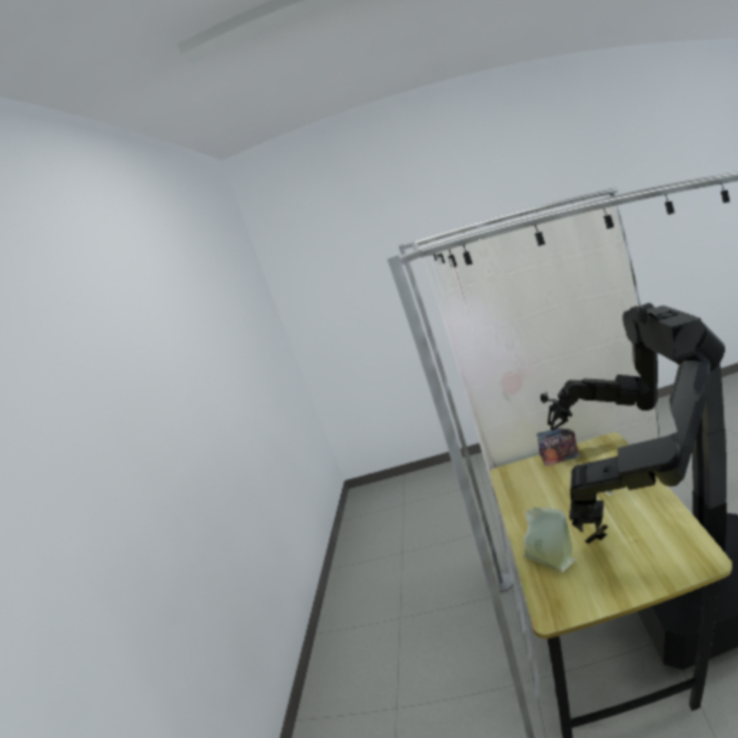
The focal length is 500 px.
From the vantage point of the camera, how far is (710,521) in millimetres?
1491

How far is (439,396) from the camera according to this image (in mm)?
906

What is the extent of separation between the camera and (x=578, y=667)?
169.1 cm

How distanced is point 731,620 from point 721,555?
1.818 feet

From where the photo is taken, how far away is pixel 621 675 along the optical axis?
155.8 centimetres

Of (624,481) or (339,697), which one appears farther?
(339,697)

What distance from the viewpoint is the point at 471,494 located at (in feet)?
3.13

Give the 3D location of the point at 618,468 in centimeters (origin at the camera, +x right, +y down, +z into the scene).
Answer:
(63.0, 23.9, 114.6)

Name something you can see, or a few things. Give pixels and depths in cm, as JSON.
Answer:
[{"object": "pale green tea pouch", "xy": [549, 544], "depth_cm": 133.3}, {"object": "pink patterned tea pouch", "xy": [562, 445], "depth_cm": 193.2}]

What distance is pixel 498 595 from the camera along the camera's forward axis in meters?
1.02

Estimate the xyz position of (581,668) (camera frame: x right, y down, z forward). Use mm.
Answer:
(881, 1206, 1678)

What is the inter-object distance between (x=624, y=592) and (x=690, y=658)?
28.77 inches

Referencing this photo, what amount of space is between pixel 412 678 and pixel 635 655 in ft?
3.25

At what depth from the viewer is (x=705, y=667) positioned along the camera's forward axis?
46.86 inches

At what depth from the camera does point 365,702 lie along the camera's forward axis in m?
1.89

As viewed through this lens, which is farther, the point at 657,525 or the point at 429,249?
the point at 657,525

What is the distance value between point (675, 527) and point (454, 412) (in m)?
1.06

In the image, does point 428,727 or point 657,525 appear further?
point 428,727
